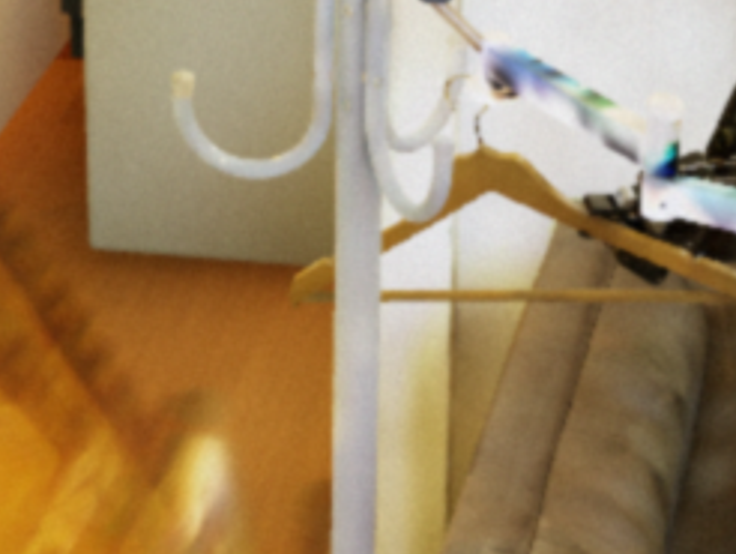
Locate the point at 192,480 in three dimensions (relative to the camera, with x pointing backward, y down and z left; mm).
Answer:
(-4180, 258, 222)

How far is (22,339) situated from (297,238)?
43.8 cm

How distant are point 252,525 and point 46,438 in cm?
35.8

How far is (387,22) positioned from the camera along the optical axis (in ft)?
8.796

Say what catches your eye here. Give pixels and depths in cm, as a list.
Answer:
- white coat stand (357, 58): 265.6 cm

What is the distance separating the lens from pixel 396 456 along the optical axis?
3379mm

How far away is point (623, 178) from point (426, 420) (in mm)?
330

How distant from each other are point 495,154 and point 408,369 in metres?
0.602

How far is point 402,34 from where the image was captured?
319.0cm

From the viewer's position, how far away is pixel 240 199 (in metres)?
4.715

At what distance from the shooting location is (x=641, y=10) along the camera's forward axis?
3170 millimetres

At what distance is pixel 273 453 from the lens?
4.250 meters

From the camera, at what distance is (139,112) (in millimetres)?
4686

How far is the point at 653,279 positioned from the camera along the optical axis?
283.7 centimetres

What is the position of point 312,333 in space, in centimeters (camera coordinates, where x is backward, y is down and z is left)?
(-457.9, 7.9, 7.7)
